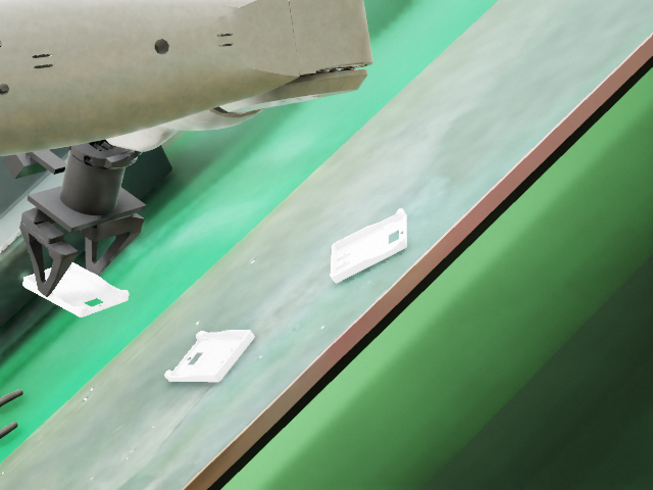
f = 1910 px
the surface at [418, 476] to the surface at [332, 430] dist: 0.29 m
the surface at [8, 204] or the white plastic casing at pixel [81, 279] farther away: The surface at [8, 204]
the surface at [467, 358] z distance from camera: 3.19 m
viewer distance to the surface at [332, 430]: 3.25 m
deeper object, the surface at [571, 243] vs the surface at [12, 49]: The surface at [571, 243]
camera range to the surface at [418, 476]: 3.00 m
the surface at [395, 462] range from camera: 3.07 m
